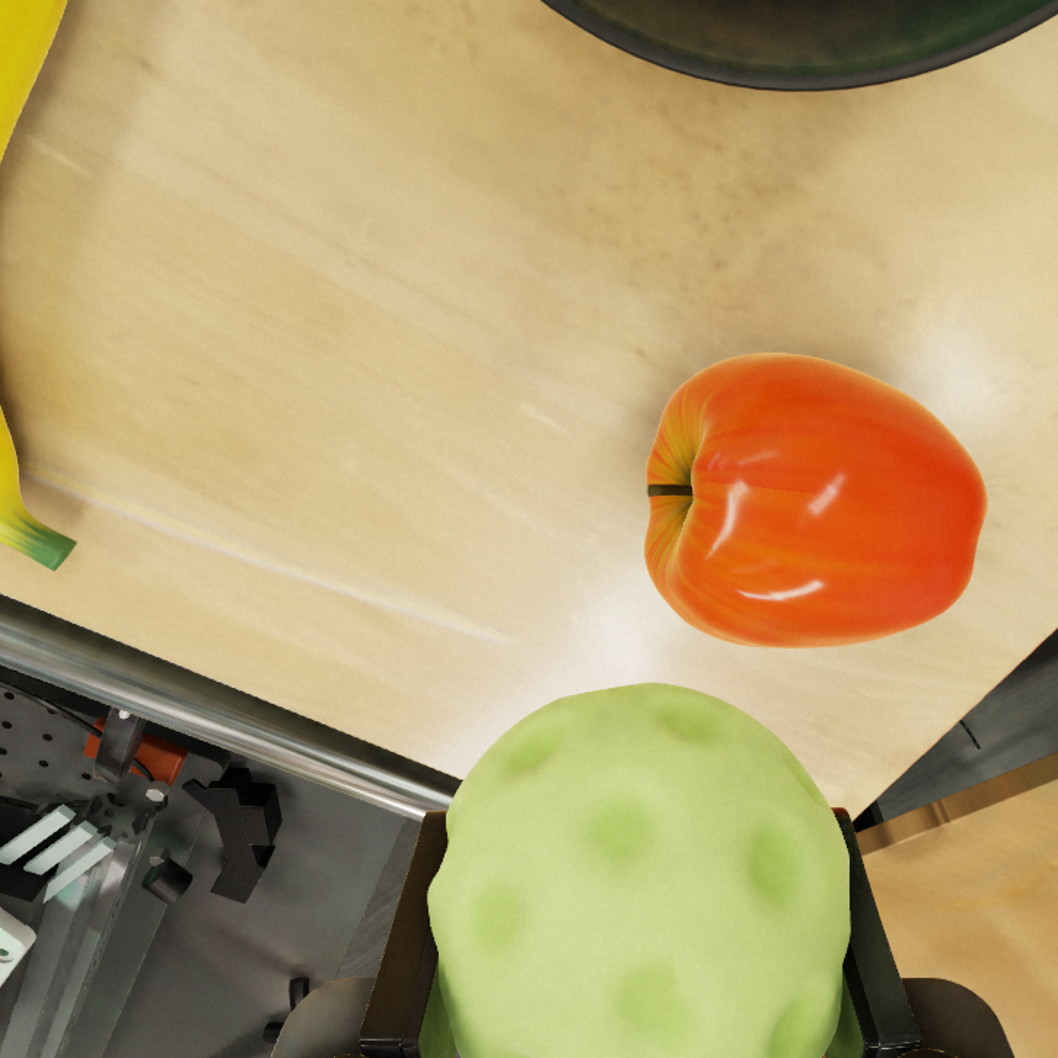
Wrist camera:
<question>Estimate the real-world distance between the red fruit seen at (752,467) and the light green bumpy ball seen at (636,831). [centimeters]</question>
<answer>9.2</answer>
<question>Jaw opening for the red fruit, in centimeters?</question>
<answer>8.5</answer>
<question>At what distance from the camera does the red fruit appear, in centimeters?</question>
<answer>17.0</answer>
